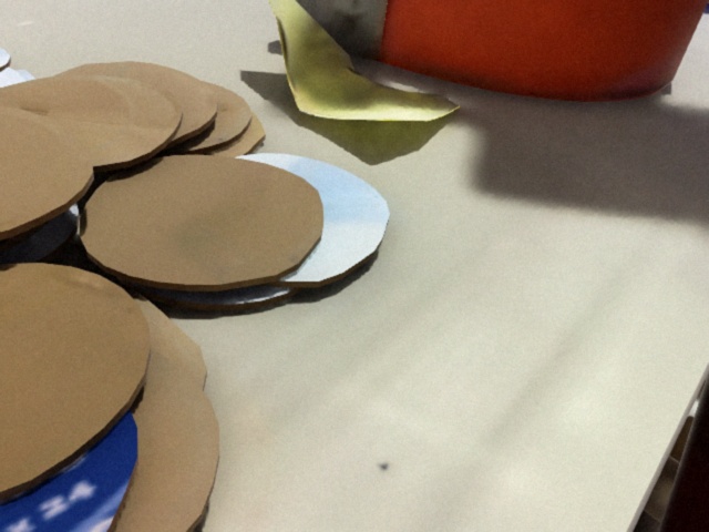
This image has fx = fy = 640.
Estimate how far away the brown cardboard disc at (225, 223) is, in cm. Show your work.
Real size ≈ 5.6 cm
Edges: (79, 223), (323, 223)
Apparent size = 323 - 79 = 244 px
Distance = focal length · real size / apparent size = 640 · 5.6 / 244 = 14.7 cm
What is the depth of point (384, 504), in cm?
10.9
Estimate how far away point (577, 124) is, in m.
0.239
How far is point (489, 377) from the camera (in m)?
0.135
